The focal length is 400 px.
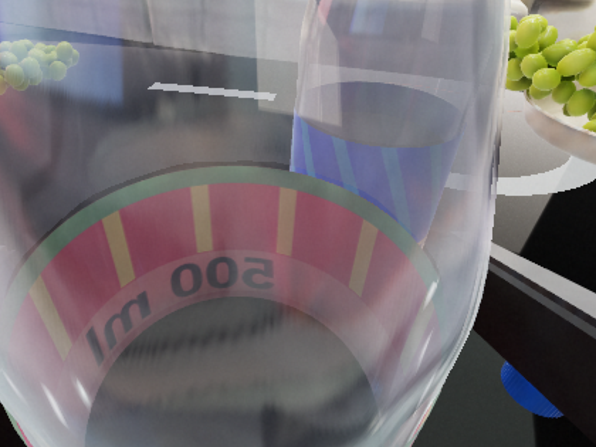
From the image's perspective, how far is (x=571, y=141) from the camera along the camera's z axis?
392 millimetres

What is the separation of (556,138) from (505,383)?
0.949 ft

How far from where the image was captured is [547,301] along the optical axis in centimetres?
5.8

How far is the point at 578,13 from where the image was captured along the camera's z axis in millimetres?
1357

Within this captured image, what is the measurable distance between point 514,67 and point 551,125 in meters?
0.07

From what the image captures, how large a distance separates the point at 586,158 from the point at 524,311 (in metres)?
0.41

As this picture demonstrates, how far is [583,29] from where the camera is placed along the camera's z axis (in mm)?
1372

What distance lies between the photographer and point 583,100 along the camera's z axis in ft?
1.31

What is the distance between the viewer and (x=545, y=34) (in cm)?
42.7

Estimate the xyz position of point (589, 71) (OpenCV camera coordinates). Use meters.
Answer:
(0.256, -0.136, 0.384)

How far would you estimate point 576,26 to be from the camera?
54.07 inches

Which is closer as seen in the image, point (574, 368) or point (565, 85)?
point (574, 368)

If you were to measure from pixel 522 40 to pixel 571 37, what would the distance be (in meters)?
1.28

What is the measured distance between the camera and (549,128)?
40.7 cm

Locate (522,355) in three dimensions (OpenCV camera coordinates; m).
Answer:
(0.032, 0.019, 0.062)

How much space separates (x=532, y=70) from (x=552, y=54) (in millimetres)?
21

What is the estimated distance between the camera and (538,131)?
0.42 m

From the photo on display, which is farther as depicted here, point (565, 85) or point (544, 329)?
point (565, 85)

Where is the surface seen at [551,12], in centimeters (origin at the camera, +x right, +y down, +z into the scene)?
(80.6, -68.7, 137.7)
